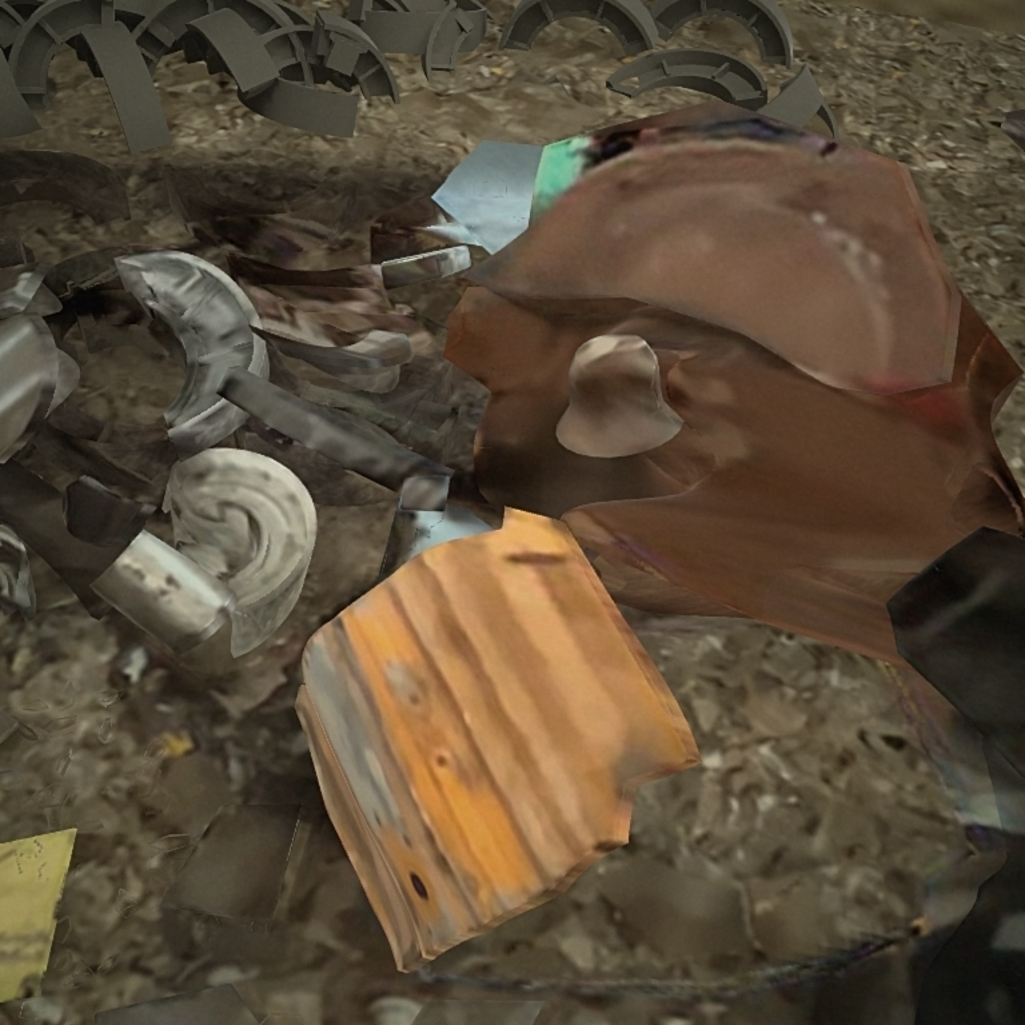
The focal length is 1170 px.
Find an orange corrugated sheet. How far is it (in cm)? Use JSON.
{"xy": [479, 698], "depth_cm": 41.5}
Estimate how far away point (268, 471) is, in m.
0.62
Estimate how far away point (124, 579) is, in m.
0.55
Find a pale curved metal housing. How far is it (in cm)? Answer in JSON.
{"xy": [256, 561], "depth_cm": 59.2}
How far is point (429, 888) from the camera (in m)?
0.42
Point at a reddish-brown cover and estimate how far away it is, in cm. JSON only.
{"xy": [686, 280], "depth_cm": 57.4}
